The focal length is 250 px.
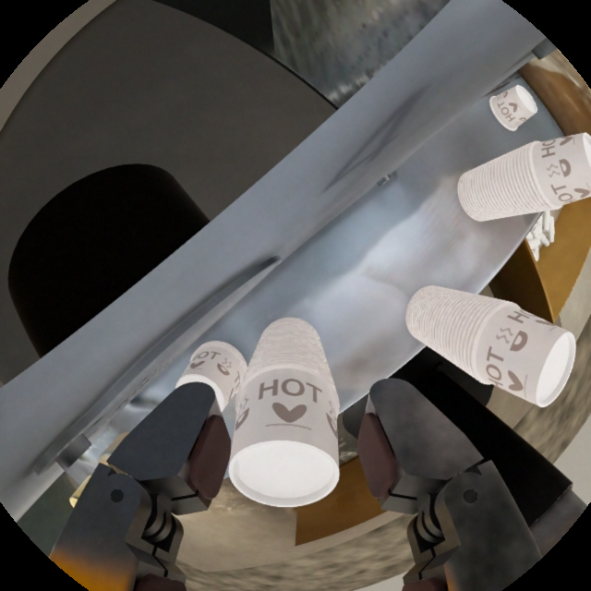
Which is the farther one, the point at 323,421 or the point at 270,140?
the point at 270,140

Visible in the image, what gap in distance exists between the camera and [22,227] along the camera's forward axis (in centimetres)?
17.2

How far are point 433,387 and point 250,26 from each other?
0.82m

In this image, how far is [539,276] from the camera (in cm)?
53.7

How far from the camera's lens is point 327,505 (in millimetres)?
1018

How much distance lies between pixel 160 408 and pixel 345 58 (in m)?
0.21

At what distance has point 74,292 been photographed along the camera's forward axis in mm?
47

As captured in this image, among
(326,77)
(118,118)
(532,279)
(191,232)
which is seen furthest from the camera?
(532,279)

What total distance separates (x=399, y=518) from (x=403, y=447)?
1.88 m

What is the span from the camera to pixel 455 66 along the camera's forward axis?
1.4 centimetres

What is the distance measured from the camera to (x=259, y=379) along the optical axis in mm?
96

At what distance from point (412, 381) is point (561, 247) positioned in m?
1.08

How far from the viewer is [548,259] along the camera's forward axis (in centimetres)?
74.8

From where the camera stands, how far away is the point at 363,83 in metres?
0.11

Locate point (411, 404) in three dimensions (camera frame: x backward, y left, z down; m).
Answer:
(-0.081, -0.044, 0.042)

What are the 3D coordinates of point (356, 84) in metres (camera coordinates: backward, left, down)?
(-0.119, -0.041, -0.139)

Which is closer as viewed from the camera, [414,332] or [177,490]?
[177,490]
